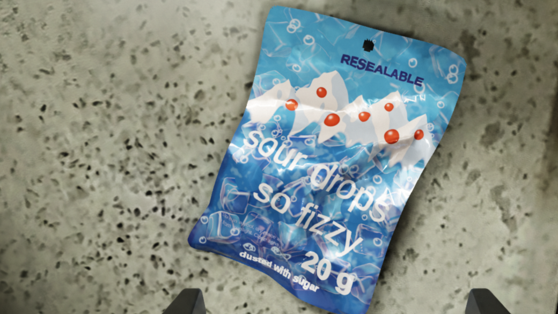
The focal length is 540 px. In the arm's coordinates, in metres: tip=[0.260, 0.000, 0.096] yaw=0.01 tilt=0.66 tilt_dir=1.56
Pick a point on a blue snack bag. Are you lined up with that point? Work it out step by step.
Blue snack bag: at (309, 117)
Going straight down, the gripper lands at: (328, 259)
Gap right in the picture ≈ -0.007 m
Gap up in the picture ≈ 0.059 m
Picture right, in the arm's axes = (cos(yaw), sin(yaw)) = (cos(0.01), sin(0.01)) = (1.000, 0.010)
Picture up, in the arm's axes = (-sin(yaw), cos(yaw)) = (-0.010, 1.000)
Move = gap right · picture right + gap up · picture up = -0.007 · (1.000, 0.010) + 0.059 · (-0.010, 1.000) = (-0.008, 0.059) m
Goal = tip + move = (0.260, 0.000) + (-0.008, 0.059) = (0.252, 0.059) m
Length of the move = √((-0.008)² + 0.059²) = 0.060 m
Lined up (within 0.02 m)? 0.060 ≥ 0.02, so no
